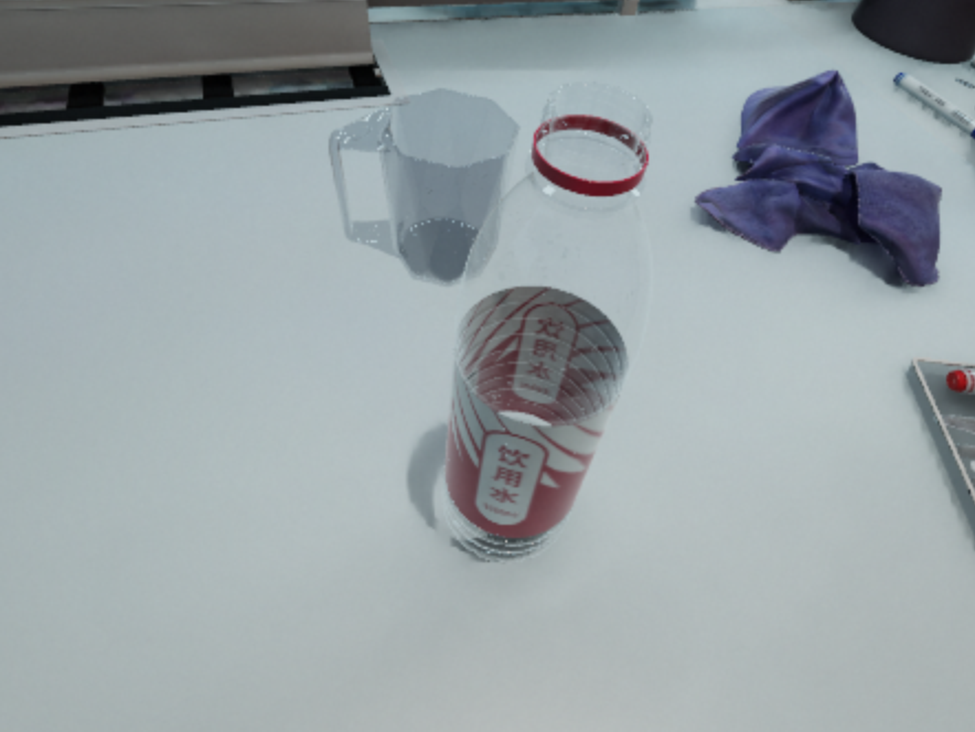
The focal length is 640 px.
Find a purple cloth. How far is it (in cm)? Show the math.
Location: (775, 201)
Endpoints: (741, 129), (939, 233)
Size in pixels = sqrt((939 - 741)**2 + (233 - 129)**2) = 224 px
Real size ~ 18.1 cm
Depth = focal length * real size / size in pixels = 640 * 18.1 / 224 = 51.7 cm
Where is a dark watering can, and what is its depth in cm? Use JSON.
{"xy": [920, 9], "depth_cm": 74.2}
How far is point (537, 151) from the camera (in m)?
0.163
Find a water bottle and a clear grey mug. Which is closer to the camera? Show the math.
Water bottle: pixel (517, 384), depth ~ 19.5 cm
Clear grey mug: pixel (431, 177), depth ~ 34.6 cm
Compare the depths: 19.5 < 34.6
Answer: water bottle
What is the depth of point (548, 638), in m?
0.283
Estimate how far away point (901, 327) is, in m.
0.448
